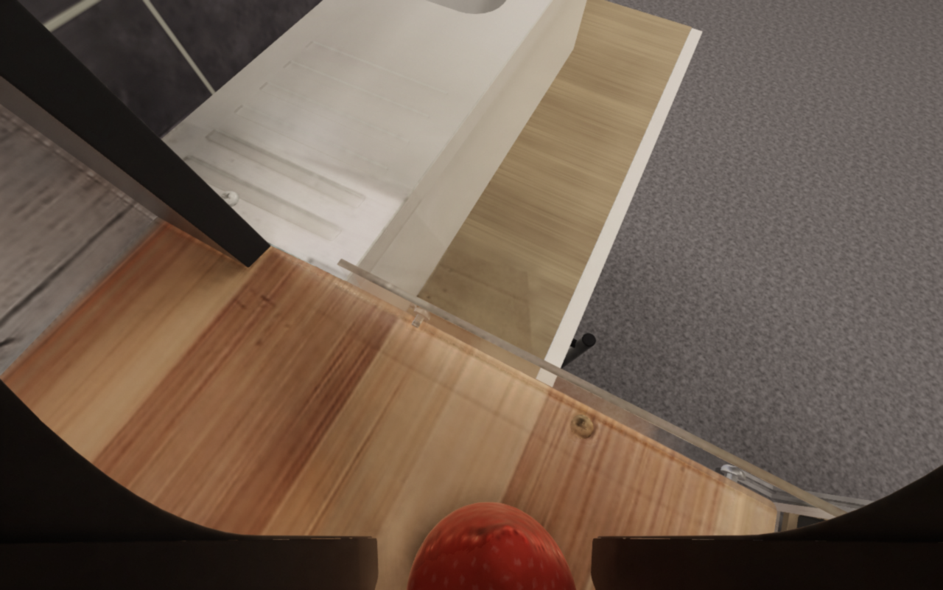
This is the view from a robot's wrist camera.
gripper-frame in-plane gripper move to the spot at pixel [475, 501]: Left 2 millimetres; up 2 millimetres.
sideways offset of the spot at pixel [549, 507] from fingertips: Right 21 millimetres.
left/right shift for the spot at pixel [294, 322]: Left 70 millimetres.
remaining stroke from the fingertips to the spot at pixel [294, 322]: 46 millimetres.
